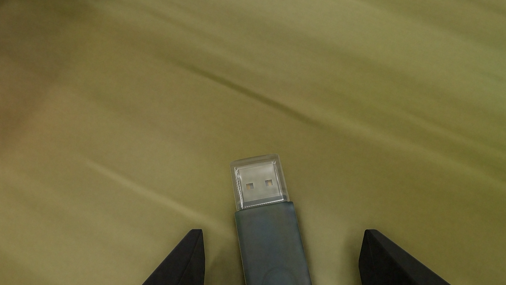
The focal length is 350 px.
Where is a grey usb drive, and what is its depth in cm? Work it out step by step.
Position in the image: (280, 231)
Endpoints: (240, 252), (302, 242)
Size in the image = √((302 − 240)² + (252 − 242)²) = 63 px
True size ≈ 1.8 cm
Depth = focal length × true size ÷ size in the image = 350 × 1.8 ÷ 63 = 10.0 cm
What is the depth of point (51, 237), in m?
0.110
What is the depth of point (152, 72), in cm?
13.3
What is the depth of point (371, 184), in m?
0.116
